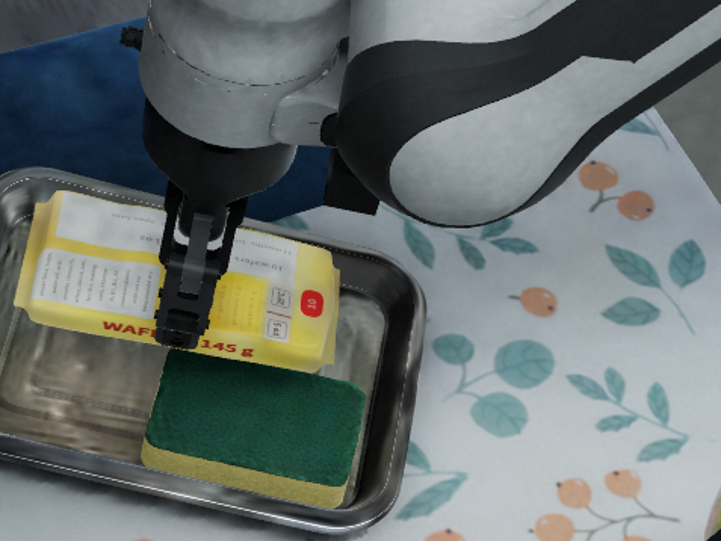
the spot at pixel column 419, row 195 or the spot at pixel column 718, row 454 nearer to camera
spot at pixel column 419, row 195
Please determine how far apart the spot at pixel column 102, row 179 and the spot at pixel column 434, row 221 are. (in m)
0.4
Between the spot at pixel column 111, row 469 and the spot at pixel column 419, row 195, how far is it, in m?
0.3
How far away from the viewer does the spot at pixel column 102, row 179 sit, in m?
1.5
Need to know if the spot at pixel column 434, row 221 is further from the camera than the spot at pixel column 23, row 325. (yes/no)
No
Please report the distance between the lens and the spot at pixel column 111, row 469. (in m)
1.4
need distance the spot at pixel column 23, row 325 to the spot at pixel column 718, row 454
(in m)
0.4
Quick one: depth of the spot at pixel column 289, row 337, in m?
1.4
